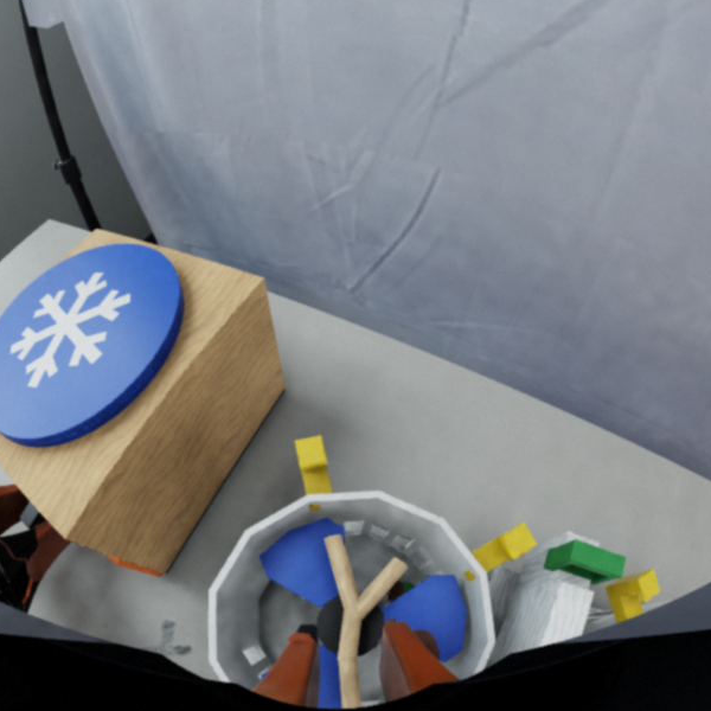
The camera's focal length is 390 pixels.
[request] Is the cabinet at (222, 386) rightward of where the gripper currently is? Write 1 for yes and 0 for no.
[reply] 0
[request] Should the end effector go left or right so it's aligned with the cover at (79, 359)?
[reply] left
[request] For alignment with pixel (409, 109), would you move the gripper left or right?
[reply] right
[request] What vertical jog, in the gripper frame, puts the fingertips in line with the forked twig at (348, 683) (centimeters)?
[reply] 3.6 centimeters down
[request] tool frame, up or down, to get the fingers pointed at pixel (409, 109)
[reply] up
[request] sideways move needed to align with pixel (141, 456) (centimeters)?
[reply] 10.0 centimeters to the left
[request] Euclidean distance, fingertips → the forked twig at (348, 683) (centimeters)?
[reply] 4.0 centimeters
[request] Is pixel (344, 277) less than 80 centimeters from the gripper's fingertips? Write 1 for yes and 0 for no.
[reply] 1
